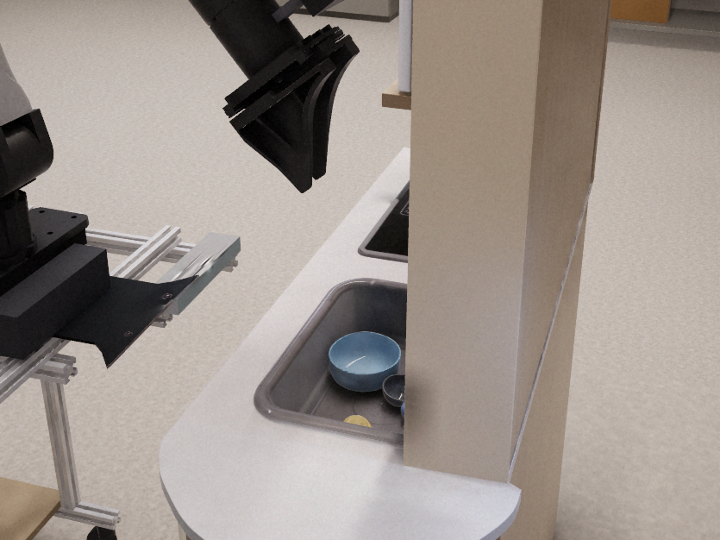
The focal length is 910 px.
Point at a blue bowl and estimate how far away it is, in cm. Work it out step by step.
Pixel: (365, 362)
Opposite edges: (329, 361), (399, 361)
Apparent size = 399 - 329 = 70 px
True size: about 6.8 cm
Distance = focal length * true size / apparent size = 910 * 6.8 / 70 = 88.4 cm
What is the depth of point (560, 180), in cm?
82.3
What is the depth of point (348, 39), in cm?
76.4
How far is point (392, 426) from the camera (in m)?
0.839
